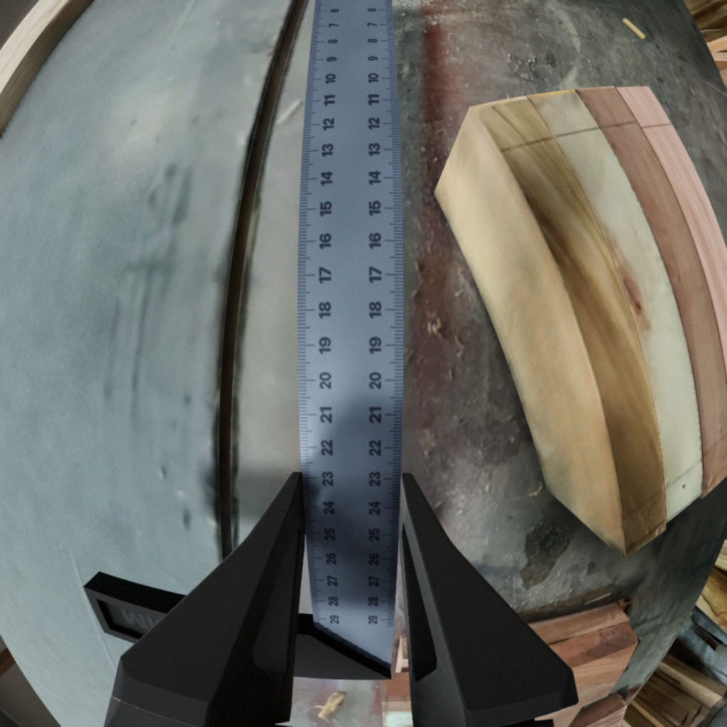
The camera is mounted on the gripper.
How far forward of the tool tip is the pinkish brown block located at (684, 172), along the tool axis?
(1) 0.05m
(2) 0.09m
-> (1)
Test item: indicate whether the pinkish brown block located at (684, 172) is located left or right of the gripper.
(1) left
(2) right
-> (2)
